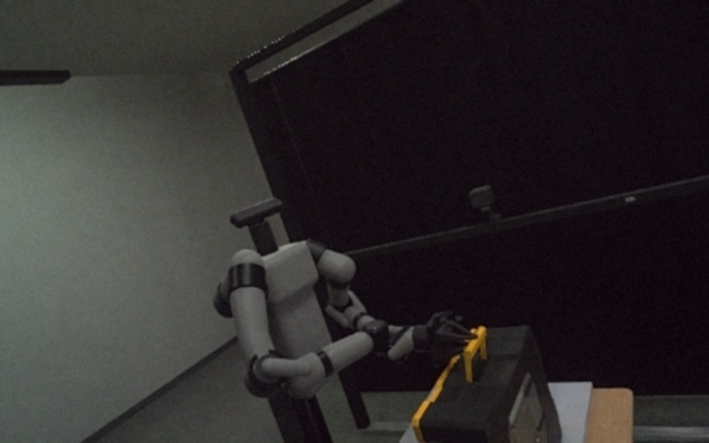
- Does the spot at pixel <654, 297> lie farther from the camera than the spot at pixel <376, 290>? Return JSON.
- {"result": false}
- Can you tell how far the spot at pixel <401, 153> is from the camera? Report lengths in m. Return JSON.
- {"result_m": 2.46}
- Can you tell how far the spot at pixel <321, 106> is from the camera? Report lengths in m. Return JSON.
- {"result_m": 2.60}
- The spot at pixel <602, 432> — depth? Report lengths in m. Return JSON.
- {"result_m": 1.19}
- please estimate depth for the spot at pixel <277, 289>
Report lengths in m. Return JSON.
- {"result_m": 1.24}
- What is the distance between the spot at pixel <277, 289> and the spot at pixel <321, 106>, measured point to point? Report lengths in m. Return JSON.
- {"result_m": 1.59}
